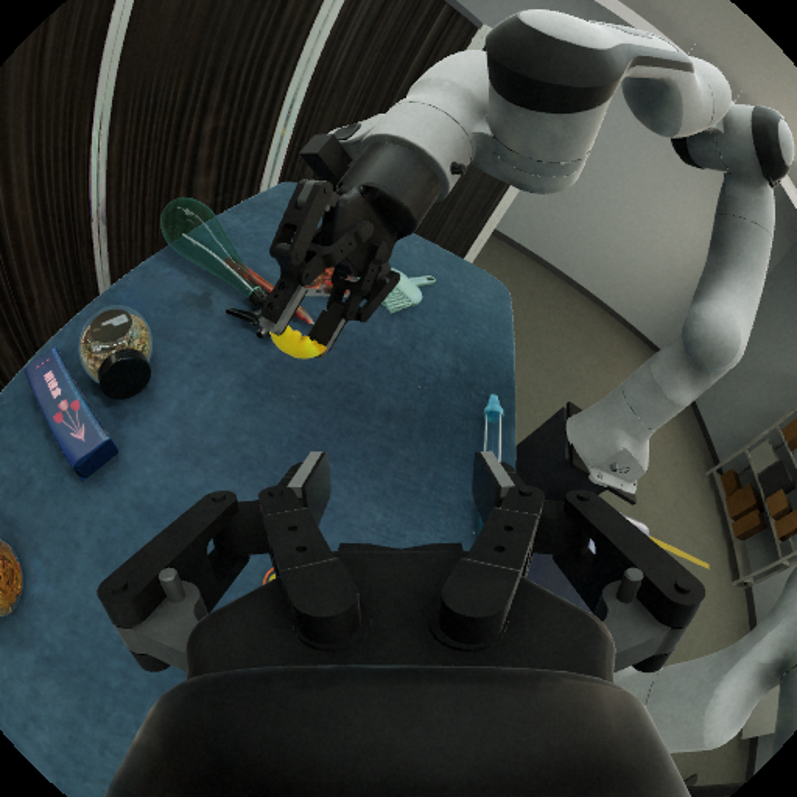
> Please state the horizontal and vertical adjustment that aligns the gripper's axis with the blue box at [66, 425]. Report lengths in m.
Move 0.341 m left and 0.017 m down.
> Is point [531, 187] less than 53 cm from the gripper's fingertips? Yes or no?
yes
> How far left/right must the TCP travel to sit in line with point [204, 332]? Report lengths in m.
Best guess: 0.273 m left.
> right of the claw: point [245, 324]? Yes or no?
no
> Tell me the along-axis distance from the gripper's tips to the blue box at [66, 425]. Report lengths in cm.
Still 9.6 cm.
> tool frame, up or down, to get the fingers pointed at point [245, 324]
Move the gripper up.
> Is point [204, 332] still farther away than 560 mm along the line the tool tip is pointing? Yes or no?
no
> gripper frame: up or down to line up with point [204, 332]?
Go up.
